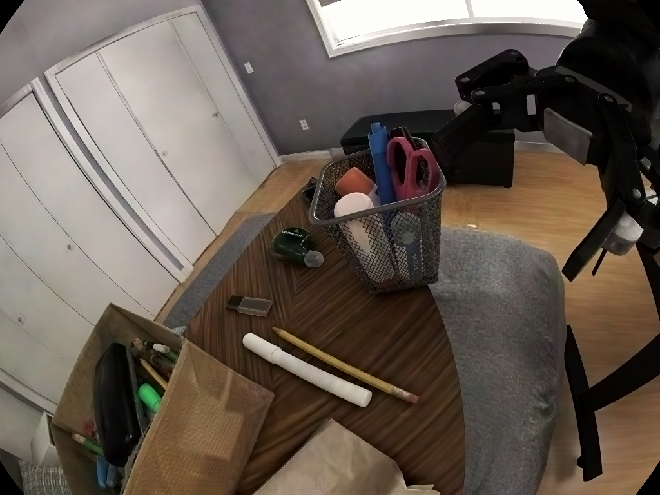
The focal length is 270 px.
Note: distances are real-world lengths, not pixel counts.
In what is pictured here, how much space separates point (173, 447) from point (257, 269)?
0.853 ft

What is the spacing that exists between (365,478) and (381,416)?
0.166ft

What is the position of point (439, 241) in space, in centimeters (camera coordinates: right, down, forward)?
(8.5, -0.5, 20.0)

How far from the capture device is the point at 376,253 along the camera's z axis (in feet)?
0.686

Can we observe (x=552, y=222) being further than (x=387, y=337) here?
Yes

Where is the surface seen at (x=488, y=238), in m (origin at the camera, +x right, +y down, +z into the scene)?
(0.537, -0.029, 0.809)

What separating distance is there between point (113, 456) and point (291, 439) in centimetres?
16.5

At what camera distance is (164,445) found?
116 mm

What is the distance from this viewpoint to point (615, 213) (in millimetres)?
63

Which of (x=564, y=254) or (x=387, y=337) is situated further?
(x=564, y=254)

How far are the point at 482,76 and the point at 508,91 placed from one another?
0.027m

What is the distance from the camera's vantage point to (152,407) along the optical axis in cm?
18.9

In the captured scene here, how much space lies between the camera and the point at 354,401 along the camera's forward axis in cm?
18.1

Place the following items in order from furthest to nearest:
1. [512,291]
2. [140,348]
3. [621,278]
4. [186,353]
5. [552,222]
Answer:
[552,222]
[621,278]
[512,291]
[140,348]
[186,353]

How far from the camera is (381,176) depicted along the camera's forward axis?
0.220 m

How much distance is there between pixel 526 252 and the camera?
0.721 metres

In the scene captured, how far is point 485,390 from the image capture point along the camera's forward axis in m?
0.500

